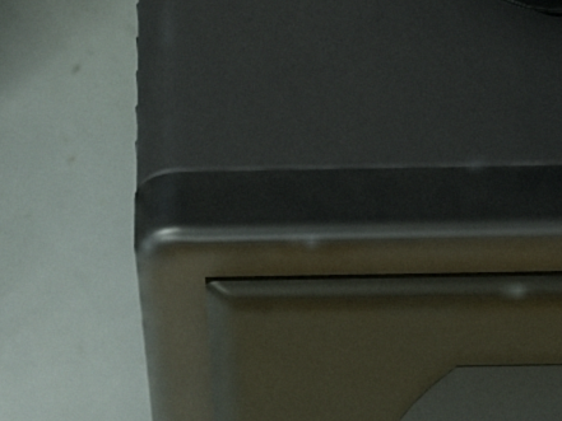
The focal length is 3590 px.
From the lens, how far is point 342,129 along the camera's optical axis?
973mm

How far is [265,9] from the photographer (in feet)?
3.260

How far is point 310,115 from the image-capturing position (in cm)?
97.6

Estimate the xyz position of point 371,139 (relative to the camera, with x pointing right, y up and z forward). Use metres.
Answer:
(0.024, 0.019, 0.972)

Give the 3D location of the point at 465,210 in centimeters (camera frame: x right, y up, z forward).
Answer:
(4.9, 0.0, 95.9)

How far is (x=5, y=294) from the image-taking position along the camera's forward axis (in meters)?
1.258

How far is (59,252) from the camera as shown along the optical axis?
1267mm

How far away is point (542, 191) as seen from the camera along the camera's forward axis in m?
0.962

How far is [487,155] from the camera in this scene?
96.8cm

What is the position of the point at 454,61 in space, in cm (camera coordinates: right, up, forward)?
(4.7, 4.1, 98.4)

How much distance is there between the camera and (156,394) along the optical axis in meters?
1.036

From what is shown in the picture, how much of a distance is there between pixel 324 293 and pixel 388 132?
0.154 ft

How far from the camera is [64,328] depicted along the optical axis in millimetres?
1251
